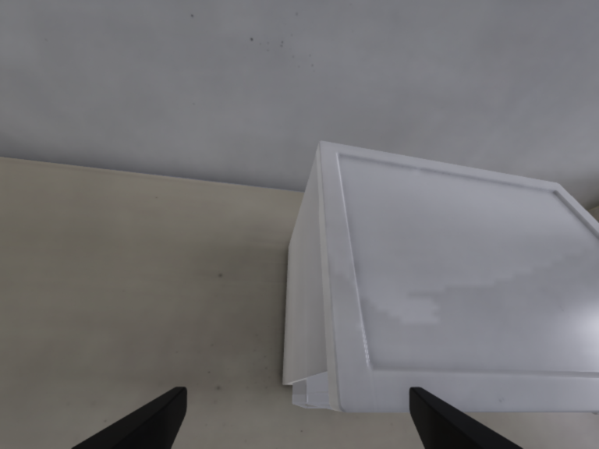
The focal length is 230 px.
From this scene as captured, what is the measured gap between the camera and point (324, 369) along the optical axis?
0.149 metres

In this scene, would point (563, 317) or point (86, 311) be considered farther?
point (86, 311)

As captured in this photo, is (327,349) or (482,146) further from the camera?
(482,146)

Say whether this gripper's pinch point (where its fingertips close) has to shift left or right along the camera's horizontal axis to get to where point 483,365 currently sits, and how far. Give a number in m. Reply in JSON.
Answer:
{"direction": "right", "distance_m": 0.121}

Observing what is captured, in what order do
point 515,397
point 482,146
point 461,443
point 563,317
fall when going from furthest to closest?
point 482,146
point 563,317
point 515,397
point 461,443

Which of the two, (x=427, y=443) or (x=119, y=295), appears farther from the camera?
(x=119, y=295)

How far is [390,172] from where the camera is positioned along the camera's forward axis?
260mm

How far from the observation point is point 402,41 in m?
0.320

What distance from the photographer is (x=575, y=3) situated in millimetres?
293

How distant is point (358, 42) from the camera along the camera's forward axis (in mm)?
320

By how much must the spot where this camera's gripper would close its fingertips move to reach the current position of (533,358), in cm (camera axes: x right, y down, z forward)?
(16.3, 2.4, 6.9)

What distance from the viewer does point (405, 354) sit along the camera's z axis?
14.3 cm

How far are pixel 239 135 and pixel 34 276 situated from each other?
38.5cm

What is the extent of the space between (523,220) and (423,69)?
0.856 ft

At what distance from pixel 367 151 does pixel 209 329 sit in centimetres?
33.3

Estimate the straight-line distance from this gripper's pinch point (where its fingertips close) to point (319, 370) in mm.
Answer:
79

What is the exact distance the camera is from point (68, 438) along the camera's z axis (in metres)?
0.247

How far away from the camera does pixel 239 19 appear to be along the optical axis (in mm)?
297

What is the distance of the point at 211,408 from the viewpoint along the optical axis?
0.931 ft

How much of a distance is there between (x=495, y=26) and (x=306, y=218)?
37.2 cm

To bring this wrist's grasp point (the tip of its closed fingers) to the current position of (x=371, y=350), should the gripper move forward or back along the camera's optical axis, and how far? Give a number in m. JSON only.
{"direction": "forward", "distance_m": 0.052}

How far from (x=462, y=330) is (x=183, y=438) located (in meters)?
0.323

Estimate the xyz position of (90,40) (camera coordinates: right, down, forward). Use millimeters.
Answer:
(-288, -253, 311)

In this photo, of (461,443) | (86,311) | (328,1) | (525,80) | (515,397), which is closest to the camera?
(461,443)

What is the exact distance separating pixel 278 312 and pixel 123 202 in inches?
14.45

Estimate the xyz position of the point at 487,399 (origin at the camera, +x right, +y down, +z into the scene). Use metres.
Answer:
(0.111, 0.103, 0.133)

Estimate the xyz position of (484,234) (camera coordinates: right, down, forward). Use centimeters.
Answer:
(18.6, 1.0, 22.6)
